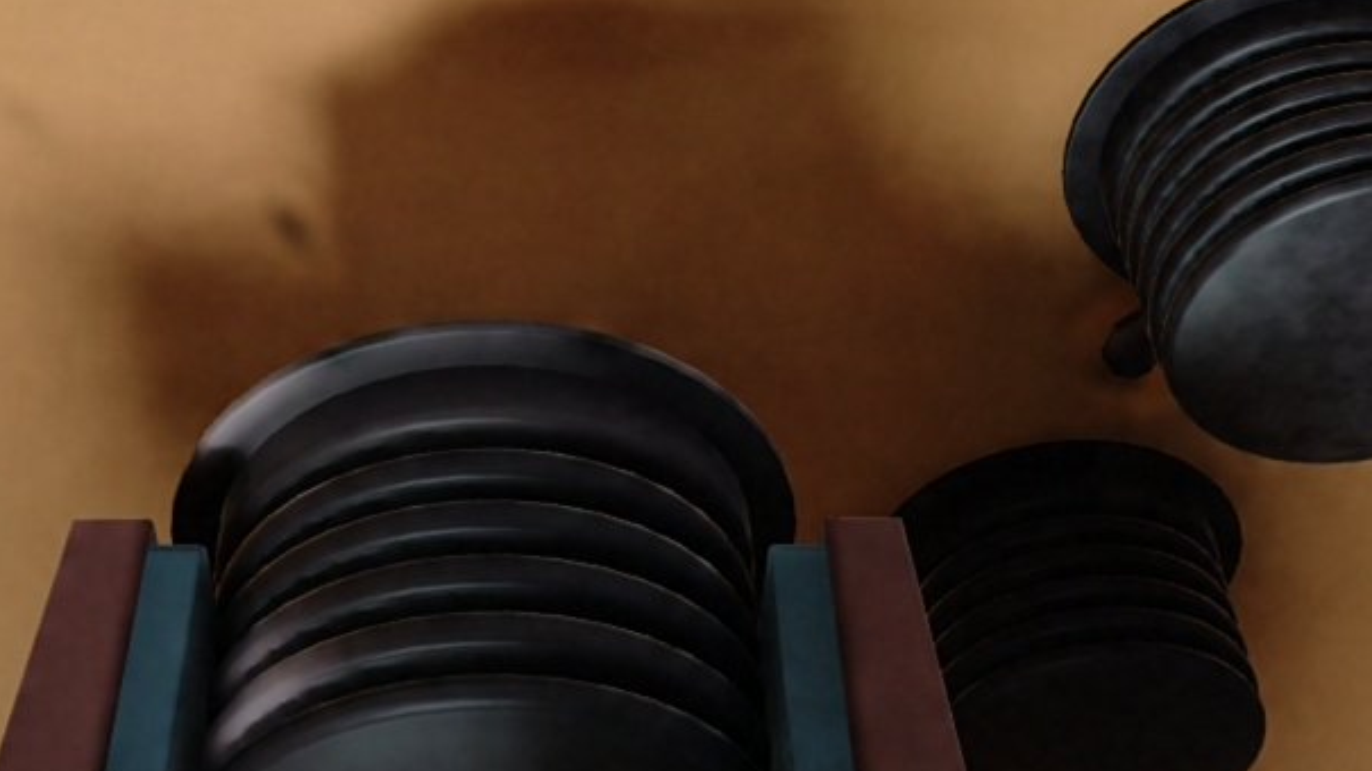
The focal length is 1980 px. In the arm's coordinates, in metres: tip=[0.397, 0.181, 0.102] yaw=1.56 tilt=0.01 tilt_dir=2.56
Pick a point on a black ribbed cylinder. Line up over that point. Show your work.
Black ribbed cylinder: at (1348, 189)
Spot straight below the gripper: (504, 18)
Gap right in the picture ≈ 0.061 m
Gap up in the picture ≈ 0.001 m
Picture right, in the arm's axes = (cos(yaw), sin(yaw)) = (cos(1.56), sin(1.56)) = (0.011, 1.000)
Picture up, in the arm's axes = (-sin(yaw), cos(yaw)) = (-1.000, 0.011)
Move = gap right * picture right + gap up * picture up = 0.061 * (0.011, 1.000) + 0.001 * (-1.000, 0.011) = (0.000, 0.061) m
New position = tip + move = (0.397, 0.181) + (0.000, 0.061) = (0.397, 0.242) m
Length of the move = sqrt(0.000^2 + 0.061^2) = 0.061 m
Lined up before moving (within 0.02 m)? 0.061 >= 0.02, so no
